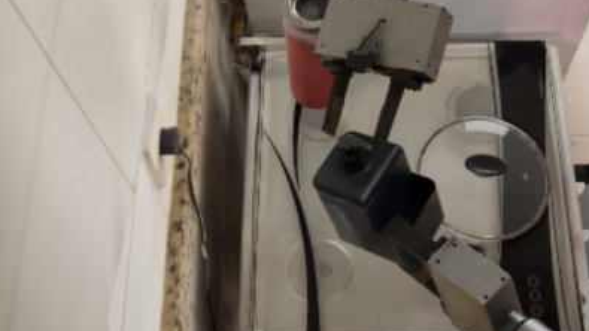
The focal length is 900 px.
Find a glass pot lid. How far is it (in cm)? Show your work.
Position in the image: (486, 173)
Endpoints: (458, 119), (514, 237)
Size in pixels = sqrt((514 - 458)^2 + (237 - 119)^2) = 131 px
Real size: about 20.2 cm
Depth = focal length * real size / size in pixels = 900 * 20.2 / 131 = 138.8 cm
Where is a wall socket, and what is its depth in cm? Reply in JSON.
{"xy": [152, 154], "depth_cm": 109.7}
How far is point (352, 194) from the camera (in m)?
1.06
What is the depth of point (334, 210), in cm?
110.2
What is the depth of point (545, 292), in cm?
129.8
